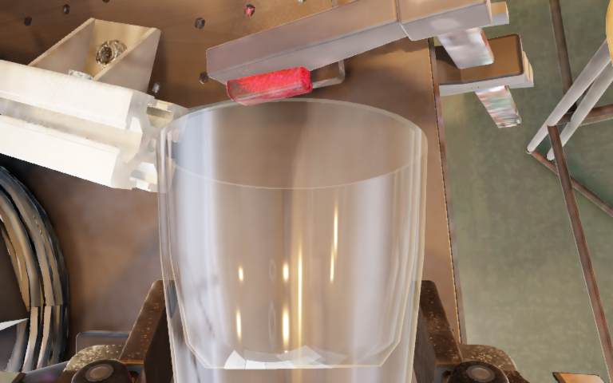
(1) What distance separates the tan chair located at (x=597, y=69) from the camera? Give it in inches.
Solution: 16.9 in
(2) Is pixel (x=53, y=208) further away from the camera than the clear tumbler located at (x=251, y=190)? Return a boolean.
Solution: true
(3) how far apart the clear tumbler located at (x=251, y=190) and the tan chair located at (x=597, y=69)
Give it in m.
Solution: 0.384 m
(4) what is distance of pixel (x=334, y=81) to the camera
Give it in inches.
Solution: 9.8 in
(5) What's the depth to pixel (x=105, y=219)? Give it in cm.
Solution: 29.1 cm
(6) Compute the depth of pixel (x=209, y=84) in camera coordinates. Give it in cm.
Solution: 26.4 cm
